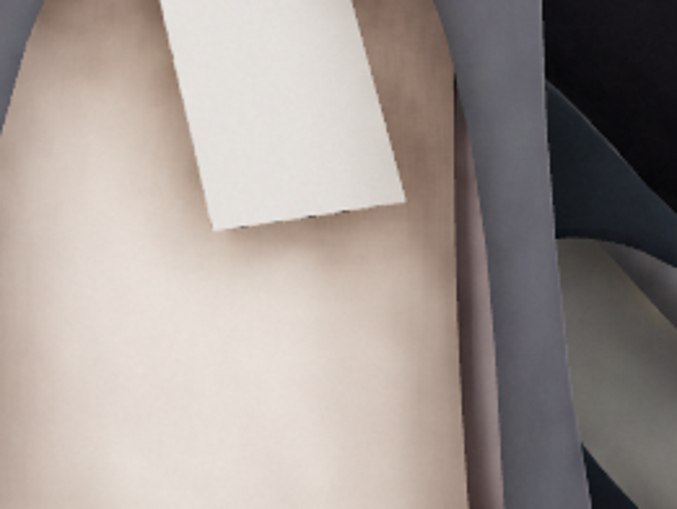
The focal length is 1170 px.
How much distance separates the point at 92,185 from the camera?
0.108 m

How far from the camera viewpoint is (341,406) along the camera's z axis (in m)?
0.104

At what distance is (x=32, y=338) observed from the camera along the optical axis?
0.336 feet

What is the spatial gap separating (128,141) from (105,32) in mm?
13

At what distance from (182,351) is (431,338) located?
0.024 m

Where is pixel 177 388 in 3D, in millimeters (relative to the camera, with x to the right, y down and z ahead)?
(-14, 12, 101)

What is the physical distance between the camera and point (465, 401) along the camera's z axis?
11.5 cm

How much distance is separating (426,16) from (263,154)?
0.086 ft

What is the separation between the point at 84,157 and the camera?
0.110m

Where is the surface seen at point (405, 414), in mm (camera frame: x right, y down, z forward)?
(6, 15, 107)

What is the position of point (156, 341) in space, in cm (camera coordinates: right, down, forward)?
(-1.6, 0.8, 10.2)

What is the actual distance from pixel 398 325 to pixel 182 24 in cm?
3.4

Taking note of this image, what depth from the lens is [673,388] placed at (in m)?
0.213

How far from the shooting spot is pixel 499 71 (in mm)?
95

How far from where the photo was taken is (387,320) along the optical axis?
110 mm

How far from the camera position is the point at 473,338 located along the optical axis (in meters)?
0.112
